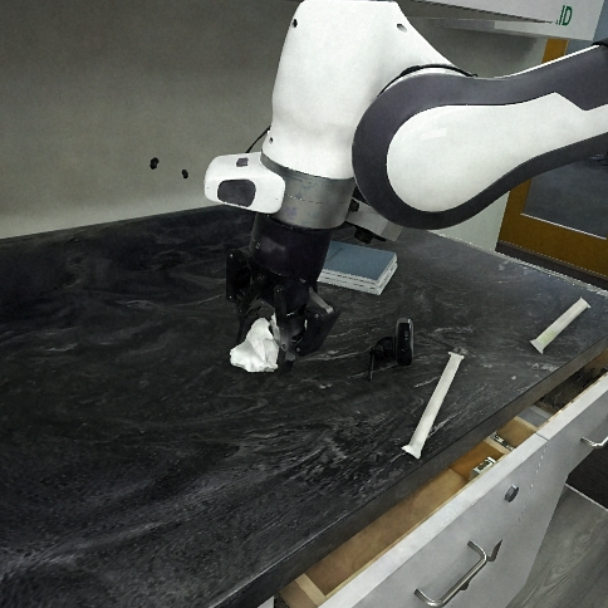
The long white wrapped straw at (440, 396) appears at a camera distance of 66.3 cm.
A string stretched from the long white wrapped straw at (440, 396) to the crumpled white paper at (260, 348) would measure 25.2 cm.
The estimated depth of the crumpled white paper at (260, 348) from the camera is 55.2 cm.
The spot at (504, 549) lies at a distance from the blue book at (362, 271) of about 59.9 cm.
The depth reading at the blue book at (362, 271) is 96.0 cm.
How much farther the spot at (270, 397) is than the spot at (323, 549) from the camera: 16.1 cm.
